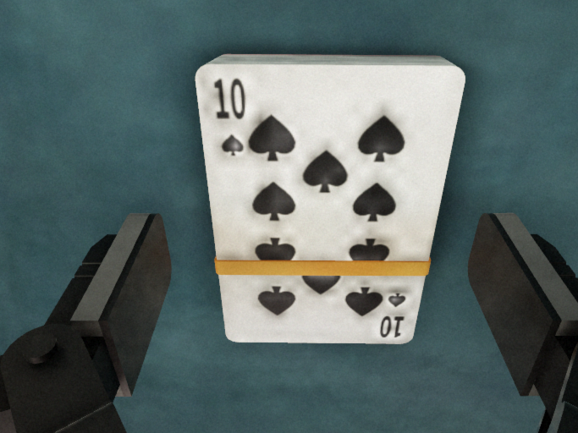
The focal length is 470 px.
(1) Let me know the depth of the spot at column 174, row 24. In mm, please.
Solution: 110
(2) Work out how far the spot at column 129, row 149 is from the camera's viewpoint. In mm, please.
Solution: 128
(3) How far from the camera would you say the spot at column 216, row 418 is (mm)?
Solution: 199
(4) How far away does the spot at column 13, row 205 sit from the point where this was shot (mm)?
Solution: 140
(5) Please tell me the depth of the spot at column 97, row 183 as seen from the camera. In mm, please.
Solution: 135
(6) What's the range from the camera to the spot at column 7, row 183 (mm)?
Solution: 136
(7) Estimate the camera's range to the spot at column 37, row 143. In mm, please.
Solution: 128
